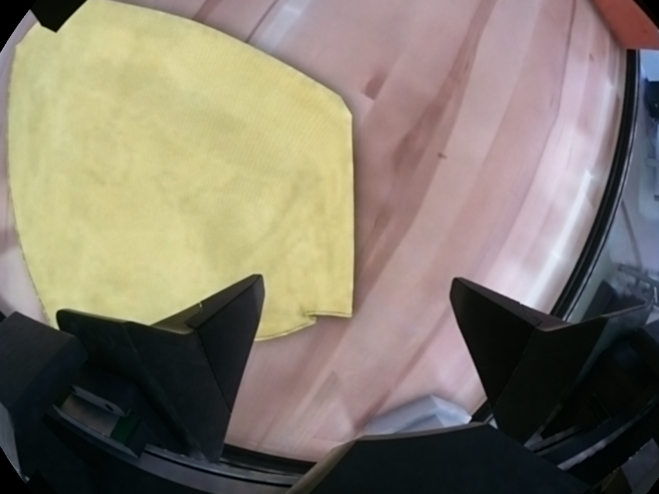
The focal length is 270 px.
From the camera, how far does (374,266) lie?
173 mm

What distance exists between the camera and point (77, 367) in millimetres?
29

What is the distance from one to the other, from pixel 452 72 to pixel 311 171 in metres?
0.119

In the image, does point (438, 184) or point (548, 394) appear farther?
point (438, 184)

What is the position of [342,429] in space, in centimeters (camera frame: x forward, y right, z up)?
(22.0, 1.1, -17.6)

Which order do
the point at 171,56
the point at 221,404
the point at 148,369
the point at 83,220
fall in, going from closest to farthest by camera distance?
the point at 148,369, the point at 221,404, the point at 171,56, the point at 83,220

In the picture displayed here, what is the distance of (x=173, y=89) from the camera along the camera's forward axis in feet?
0.386

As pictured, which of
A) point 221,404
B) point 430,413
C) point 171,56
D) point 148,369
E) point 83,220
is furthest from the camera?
point 430,413

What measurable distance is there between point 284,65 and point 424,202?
118 millimetres

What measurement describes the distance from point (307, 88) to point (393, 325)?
0.165 m

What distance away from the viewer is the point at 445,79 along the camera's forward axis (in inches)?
5.62

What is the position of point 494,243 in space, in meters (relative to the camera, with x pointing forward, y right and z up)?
(0.182, 0.127, 0.003)

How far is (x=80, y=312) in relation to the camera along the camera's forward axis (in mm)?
38

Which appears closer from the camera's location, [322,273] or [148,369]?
[148,369]

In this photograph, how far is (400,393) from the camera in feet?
0.700

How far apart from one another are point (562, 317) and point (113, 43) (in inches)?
17.30

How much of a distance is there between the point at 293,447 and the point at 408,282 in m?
0.205

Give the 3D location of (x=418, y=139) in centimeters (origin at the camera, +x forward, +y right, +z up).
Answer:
(15.3, 5.5, 6.7)

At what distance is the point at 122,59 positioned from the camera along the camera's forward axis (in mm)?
101

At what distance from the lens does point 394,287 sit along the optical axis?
0.180 meters

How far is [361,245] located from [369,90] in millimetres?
96

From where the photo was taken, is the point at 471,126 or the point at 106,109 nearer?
the point at 106,109

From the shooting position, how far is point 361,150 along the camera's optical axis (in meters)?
0.151
